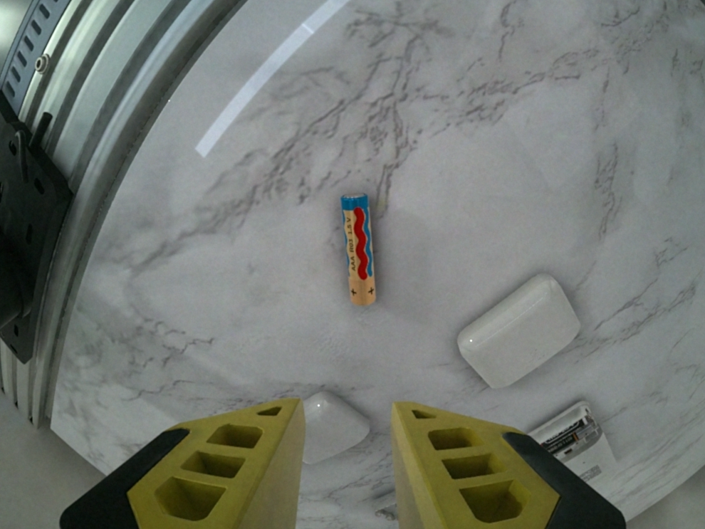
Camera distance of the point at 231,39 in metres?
around 0.102 m
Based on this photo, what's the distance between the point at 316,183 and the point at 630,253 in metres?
around 0.152 m
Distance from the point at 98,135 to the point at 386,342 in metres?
around 0.181 m
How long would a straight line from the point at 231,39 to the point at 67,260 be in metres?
around 0.159 m
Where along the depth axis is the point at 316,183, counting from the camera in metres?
around 0.124 m
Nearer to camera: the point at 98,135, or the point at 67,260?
the point at 98,135
